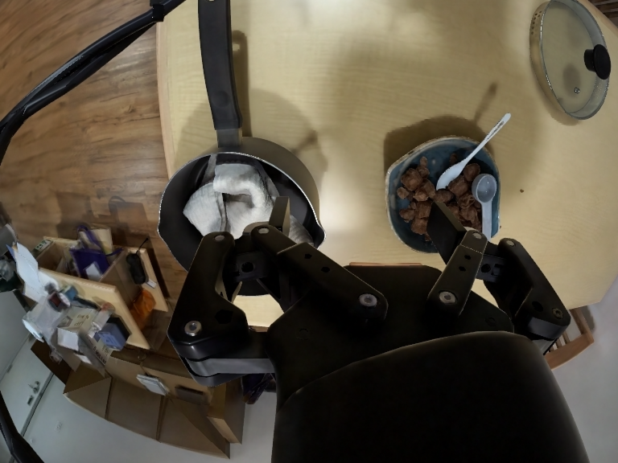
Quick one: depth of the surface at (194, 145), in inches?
Looks like 13.4 in.
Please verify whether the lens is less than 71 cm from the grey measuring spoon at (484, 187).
Yes
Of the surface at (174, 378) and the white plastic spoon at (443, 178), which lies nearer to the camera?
I'd say the white plastic spoon at (443, 178).
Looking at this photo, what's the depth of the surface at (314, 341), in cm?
Around 6.8 cm.
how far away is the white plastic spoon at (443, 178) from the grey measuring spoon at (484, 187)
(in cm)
Straight line: 6.7 cm.
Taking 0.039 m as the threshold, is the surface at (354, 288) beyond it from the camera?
Yes
